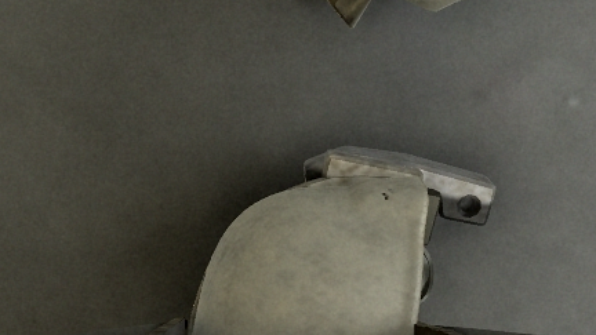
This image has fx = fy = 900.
| point (309, 175) z distance from camera (mm) | 214 |
| straight-line distance point (389, 332) to point (367, 254) (mm) | 17 |
| point (367, 254) z-depth (mm) | 191 |
| less depth (point (462, 185) vs point (389, 332)) | point (389, 332) |
| estimated depth of point (351, 262) (mm) | 189 |
